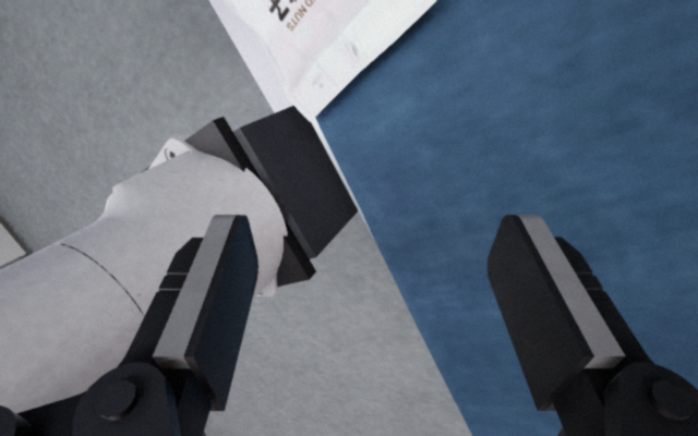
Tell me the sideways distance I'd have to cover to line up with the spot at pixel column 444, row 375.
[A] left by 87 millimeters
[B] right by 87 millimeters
[B] right by 87 millimeters
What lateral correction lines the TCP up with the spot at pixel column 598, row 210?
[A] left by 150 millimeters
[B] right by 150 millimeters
[B] right by 150 millimeters
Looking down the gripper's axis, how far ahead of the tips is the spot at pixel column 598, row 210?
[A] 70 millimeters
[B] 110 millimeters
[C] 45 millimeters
[B] 110 millimeters
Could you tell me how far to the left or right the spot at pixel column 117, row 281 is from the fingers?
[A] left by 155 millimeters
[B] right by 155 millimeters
[A] left by 155 millimeters
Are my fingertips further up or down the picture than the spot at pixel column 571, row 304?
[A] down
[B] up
[B] up
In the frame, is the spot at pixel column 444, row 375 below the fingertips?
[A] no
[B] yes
[B] yes
